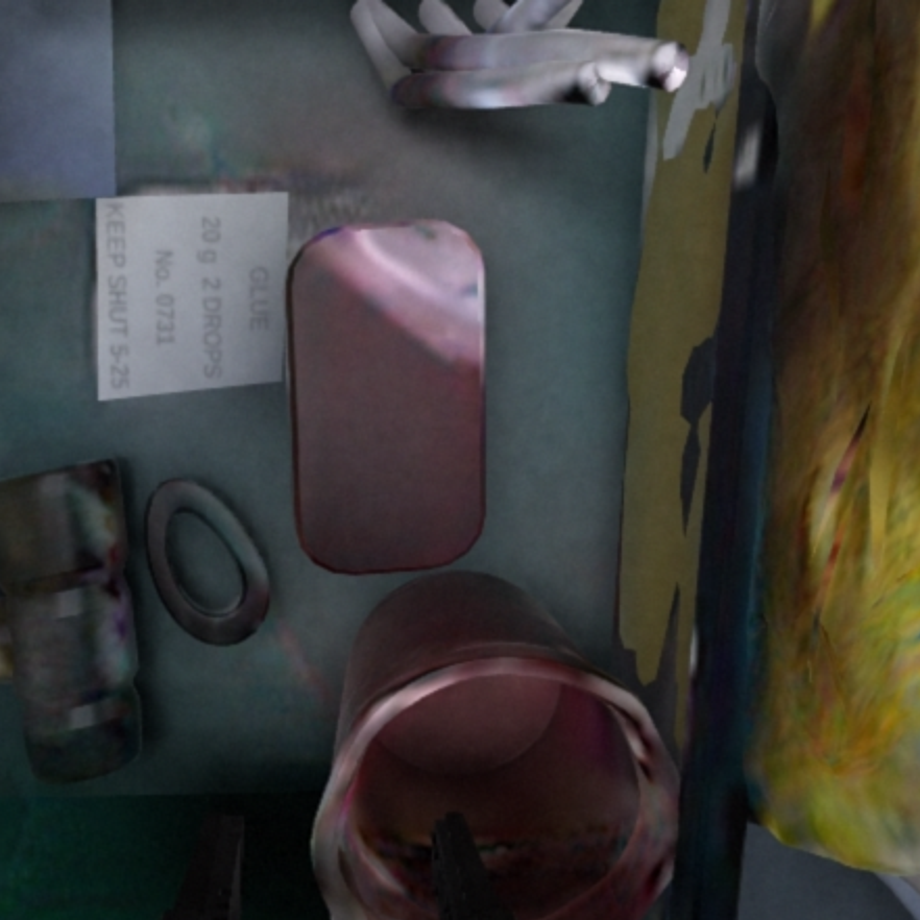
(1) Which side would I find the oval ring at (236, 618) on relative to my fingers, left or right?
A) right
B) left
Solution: B
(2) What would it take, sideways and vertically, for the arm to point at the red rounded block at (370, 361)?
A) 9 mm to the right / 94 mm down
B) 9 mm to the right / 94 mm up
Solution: B
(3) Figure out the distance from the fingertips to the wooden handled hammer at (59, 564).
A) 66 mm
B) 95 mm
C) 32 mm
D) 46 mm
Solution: B
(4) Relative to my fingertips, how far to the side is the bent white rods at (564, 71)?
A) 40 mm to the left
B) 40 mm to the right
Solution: B
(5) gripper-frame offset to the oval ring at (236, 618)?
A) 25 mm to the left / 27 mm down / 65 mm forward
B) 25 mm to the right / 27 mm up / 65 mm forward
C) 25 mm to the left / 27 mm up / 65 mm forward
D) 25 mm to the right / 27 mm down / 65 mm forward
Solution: C
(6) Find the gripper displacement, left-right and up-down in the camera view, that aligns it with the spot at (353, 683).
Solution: 5 mm to the right / 20 mm up
